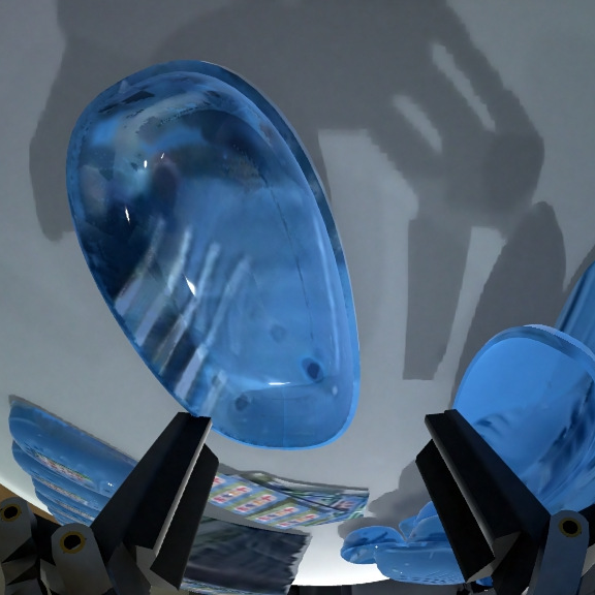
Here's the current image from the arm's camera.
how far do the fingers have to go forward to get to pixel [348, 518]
I'd say 2in.
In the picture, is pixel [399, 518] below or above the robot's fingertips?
Pixel [399, 518] appears below the robot's fingertips in the picture.
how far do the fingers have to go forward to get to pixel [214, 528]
I'd say 2in.
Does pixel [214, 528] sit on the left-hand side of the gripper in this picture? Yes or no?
Yes
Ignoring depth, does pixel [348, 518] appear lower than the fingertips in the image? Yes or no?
Yes.
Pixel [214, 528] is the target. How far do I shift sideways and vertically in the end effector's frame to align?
Move the gripper 3in left and 6in down.
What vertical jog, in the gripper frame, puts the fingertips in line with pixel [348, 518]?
It's 5in down.
